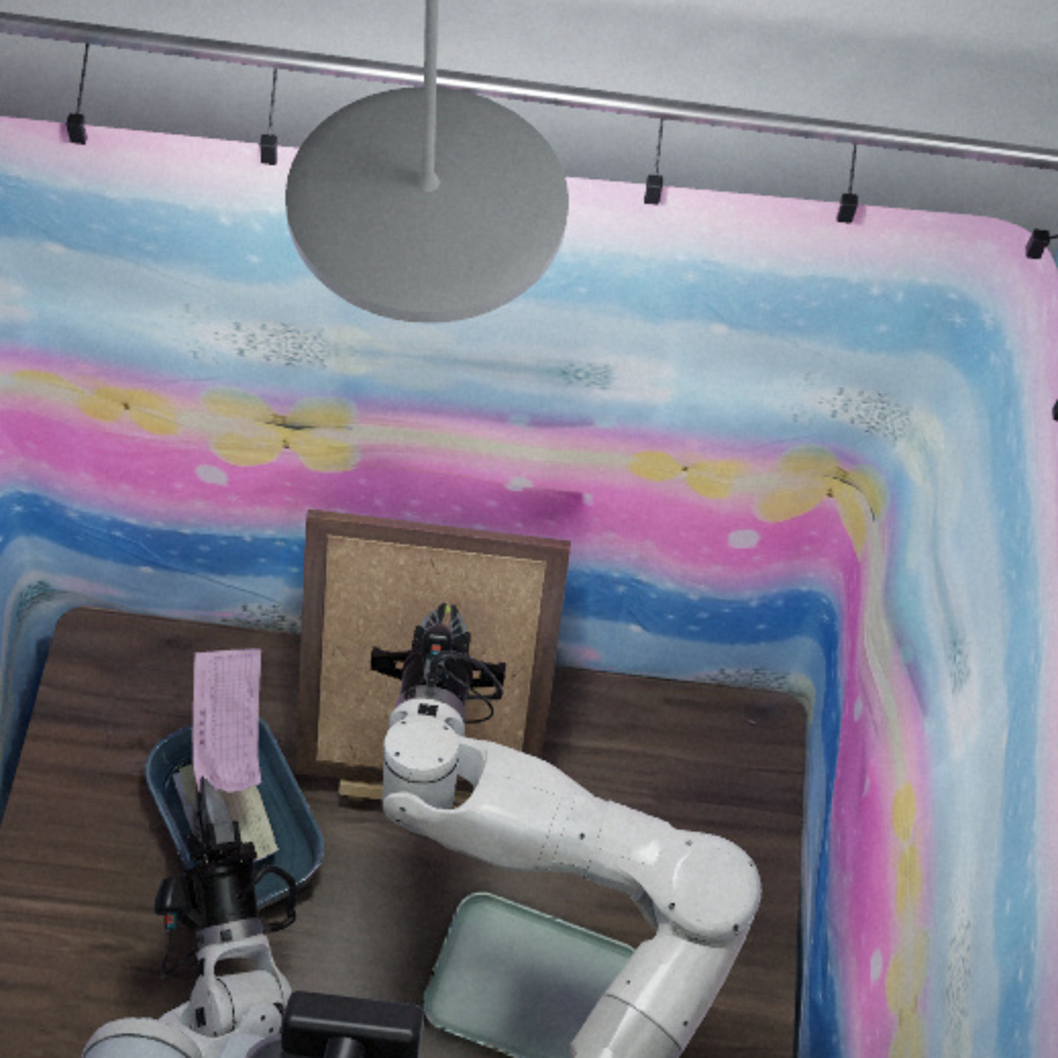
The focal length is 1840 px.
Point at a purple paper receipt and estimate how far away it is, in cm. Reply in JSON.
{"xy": [221, 696], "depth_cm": 215.8}
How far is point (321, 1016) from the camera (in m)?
1.634
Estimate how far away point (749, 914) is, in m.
1.793
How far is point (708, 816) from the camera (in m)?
2.368
